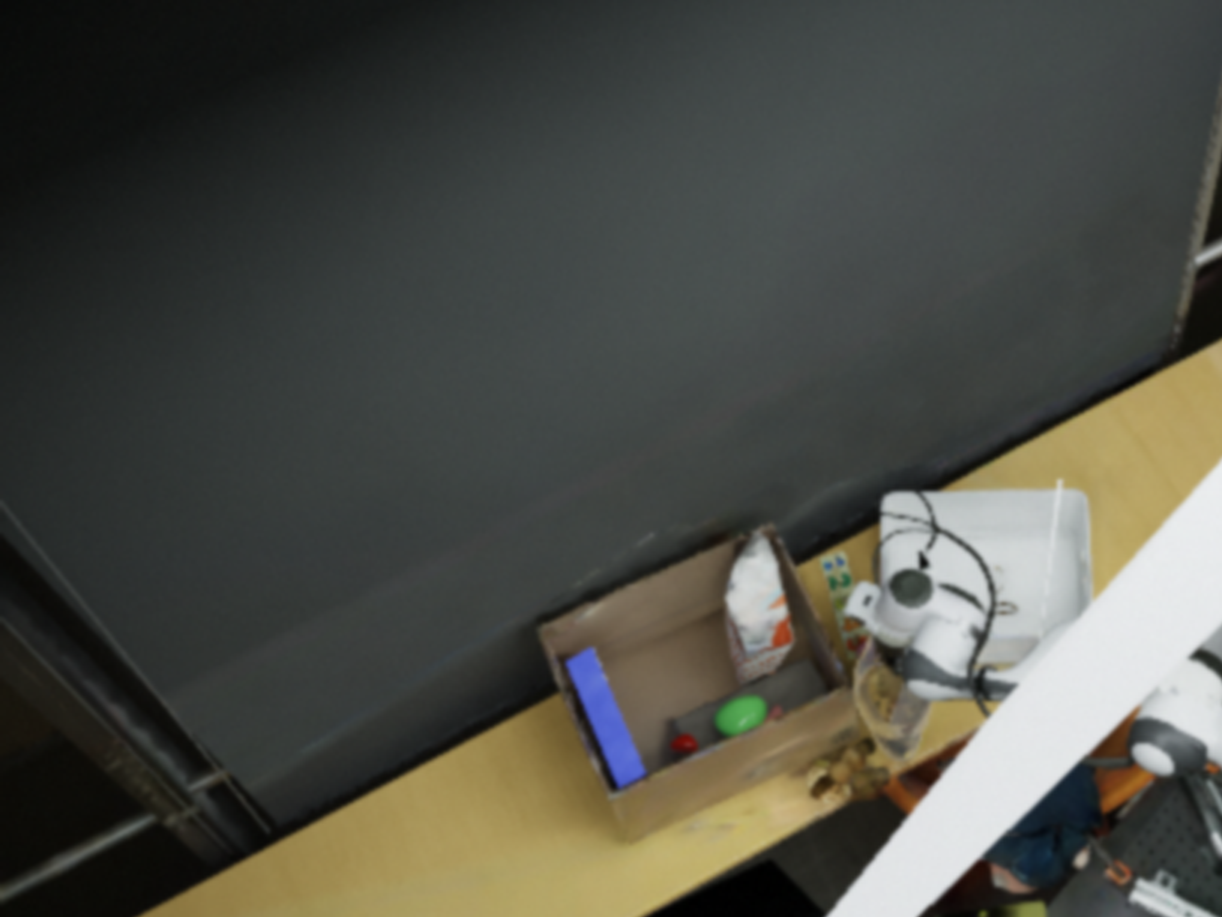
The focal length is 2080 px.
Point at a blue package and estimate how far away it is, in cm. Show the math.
Location: (624, 768)
Edges: (578, 653), (632, 782)
Size in pixels = sqrt((632 - 578)^2 + (782 - 653)^2) = 140 px
Physical size: about 25.2 cm
Distance = focal length * physical size / size in pixels = 2080 * 25.2 / 140 = 374.4 cm
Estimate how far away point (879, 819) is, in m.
4.477
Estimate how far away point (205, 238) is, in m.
2.460
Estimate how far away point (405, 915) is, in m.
3.684
